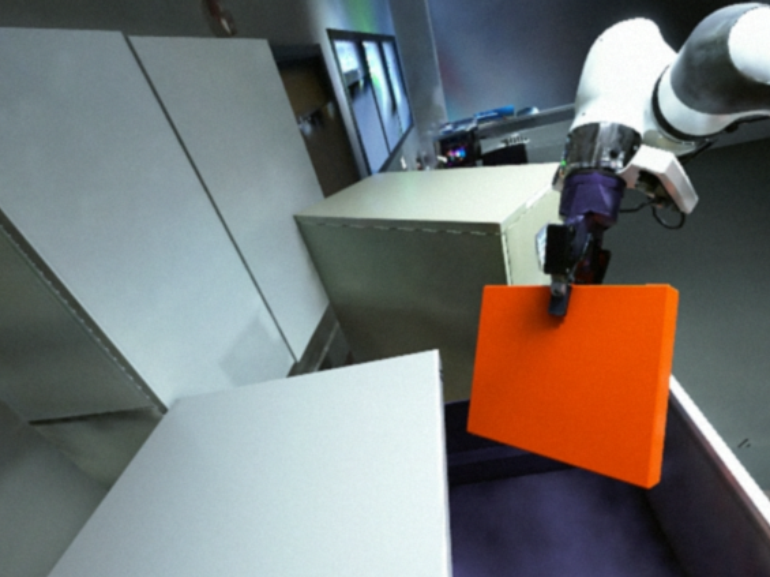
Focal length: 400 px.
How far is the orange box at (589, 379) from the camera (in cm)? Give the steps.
Actual span ~ 23.9 cm
Edges: (474, 368), (668, 388)
Apparent span = sqrt((668 - 474)**2 + (388 - 368)**2) = 195 px
Depth = focal length * actual span / apparent span = 400 * 23.9 / 195 = 49.0 cm
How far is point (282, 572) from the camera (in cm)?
40.1
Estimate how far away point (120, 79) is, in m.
0.67
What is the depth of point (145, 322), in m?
0.66
